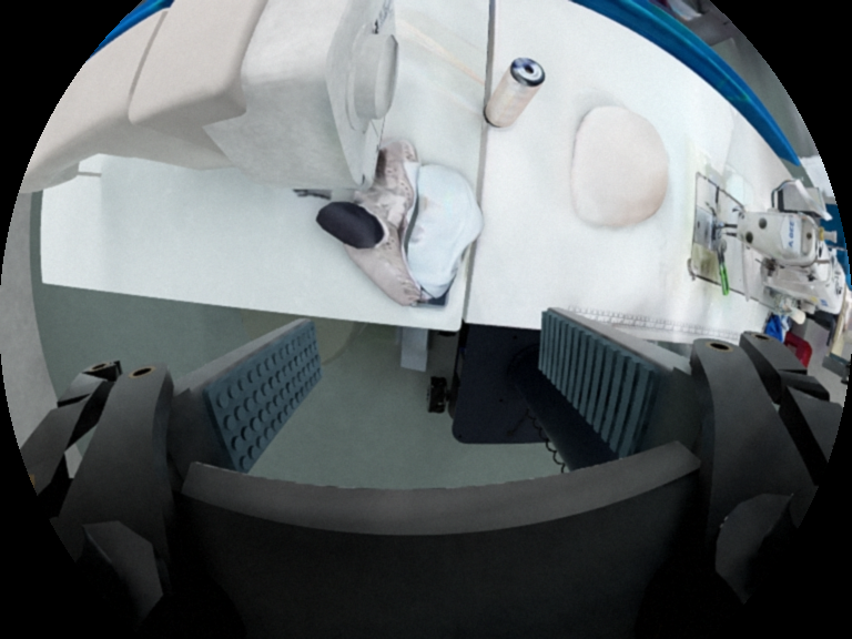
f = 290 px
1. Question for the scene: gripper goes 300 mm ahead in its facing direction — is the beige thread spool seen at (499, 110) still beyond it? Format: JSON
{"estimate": false}
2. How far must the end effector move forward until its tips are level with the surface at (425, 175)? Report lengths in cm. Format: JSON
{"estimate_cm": 19.9}
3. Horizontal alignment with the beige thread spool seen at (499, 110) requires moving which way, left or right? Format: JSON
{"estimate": "right"}
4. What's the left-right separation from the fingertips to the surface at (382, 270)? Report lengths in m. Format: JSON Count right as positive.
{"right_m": -0.048}
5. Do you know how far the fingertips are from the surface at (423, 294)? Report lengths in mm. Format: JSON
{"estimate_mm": 217}
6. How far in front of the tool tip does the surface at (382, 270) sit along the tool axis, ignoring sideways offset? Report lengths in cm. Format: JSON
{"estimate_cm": 20.2}
